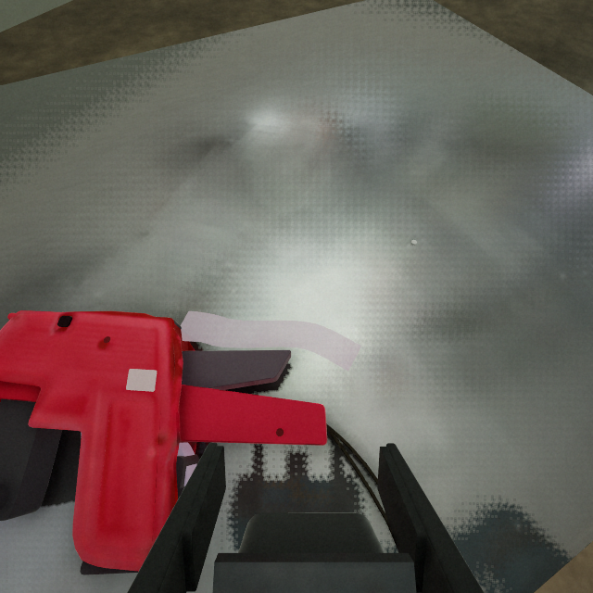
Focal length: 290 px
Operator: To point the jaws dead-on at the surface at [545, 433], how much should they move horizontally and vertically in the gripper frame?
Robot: right 181 mm / down 36 mm
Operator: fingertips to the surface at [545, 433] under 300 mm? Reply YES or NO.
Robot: YES
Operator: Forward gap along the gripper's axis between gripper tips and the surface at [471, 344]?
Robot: 115 mm
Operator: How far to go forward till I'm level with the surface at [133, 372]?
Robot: 61 mm
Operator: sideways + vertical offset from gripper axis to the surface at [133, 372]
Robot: left 109 mm / up 18 mm
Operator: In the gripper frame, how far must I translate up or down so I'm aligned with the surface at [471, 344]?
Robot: up 18 mm
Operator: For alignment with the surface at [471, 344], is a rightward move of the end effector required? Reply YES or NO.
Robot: YES
